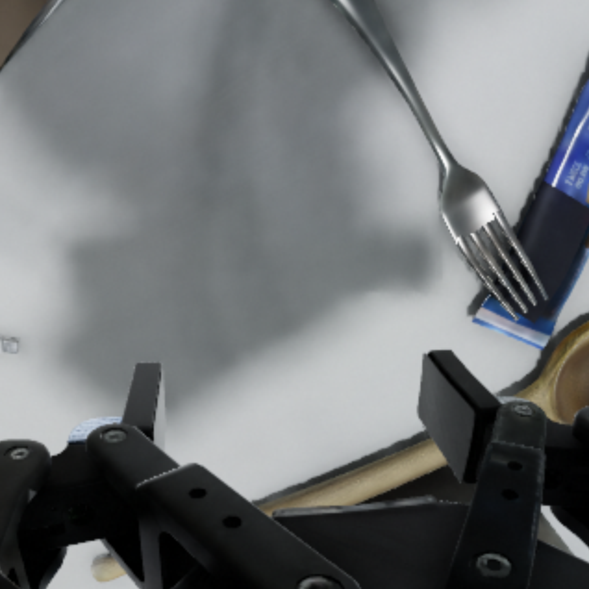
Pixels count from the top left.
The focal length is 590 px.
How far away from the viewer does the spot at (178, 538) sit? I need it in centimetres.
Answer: Around 8.3 cm
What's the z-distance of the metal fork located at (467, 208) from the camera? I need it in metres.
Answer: Around 0.246 m
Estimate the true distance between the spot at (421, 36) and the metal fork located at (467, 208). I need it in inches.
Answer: Around 2.9 in
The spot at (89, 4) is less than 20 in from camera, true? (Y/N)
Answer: Y
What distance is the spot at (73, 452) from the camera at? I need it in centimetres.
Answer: Around 11.2 cm
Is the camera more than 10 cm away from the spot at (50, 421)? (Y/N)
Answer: Y
